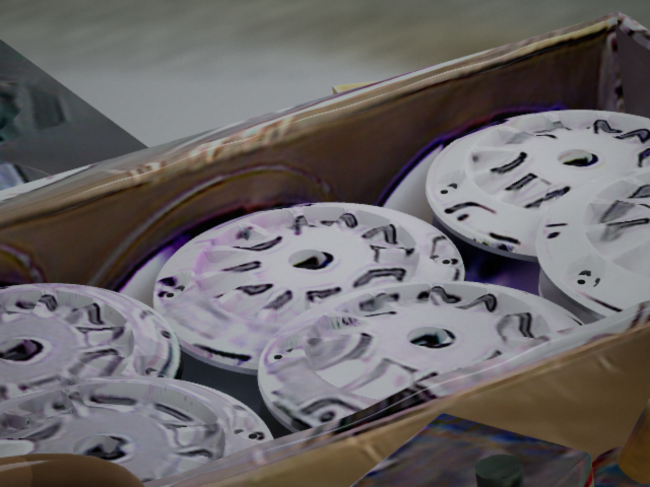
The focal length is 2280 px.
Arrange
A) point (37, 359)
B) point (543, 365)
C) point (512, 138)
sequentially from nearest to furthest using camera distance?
point (543, 365) → point (37, 359) → point (512, 138)

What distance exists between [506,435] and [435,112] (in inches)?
22.63

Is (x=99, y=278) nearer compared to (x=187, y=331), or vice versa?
(x=187, y=331)

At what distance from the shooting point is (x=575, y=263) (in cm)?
96.7

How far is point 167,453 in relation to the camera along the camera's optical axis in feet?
2.869

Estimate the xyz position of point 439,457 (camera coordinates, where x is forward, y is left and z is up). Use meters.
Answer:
(0.547, -0.027, -0.051)

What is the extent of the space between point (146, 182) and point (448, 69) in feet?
0.539

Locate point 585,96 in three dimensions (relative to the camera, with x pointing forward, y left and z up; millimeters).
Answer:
(1154, -132, 74)

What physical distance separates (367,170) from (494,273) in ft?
0.324

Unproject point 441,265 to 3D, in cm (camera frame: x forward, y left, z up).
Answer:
(101.7, -5.2, -1.0)

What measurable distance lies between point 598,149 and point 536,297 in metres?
0.129

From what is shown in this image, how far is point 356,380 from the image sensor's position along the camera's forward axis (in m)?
0.913

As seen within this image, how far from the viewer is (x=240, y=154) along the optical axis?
1.072 metres

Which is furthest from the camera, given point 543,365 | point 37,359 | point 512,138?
point 512,138

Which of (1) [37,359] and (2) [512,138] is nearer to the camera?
(1) [37,359]

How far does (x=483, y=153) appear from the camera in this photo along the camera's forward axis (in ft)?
3.566

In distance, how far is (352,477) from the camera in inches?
32.58

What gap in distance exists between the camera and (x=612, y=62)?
1156mm

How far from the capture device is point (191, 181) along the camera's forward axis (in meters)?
1.064

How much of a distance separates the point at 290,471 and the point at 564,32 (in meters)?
0.384

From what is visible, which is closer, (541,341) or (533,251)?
(541,341)

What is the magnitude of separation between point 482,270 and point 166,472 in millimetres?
235

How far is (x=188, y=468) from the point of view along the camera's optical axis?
0.871m
